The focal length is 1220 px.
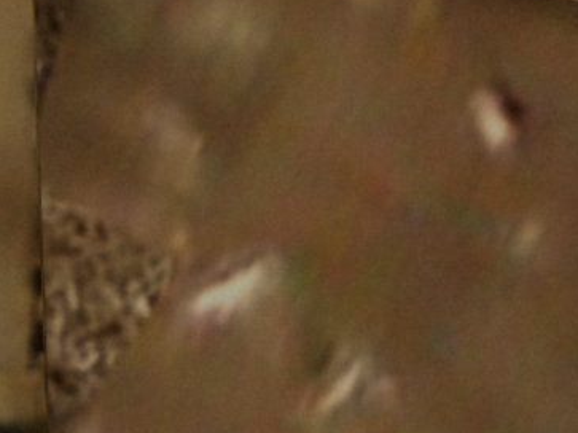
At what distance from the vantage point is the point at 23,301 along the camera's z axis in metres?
0.156

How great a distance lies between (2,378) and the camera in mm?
156

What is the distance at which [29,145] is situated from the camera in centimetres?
15.6

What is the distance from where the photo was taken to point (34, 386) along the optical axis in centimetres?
15.7

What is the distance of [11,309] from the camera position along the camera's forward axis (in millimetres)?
156

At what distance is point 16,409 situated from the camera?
15.7 centimetres
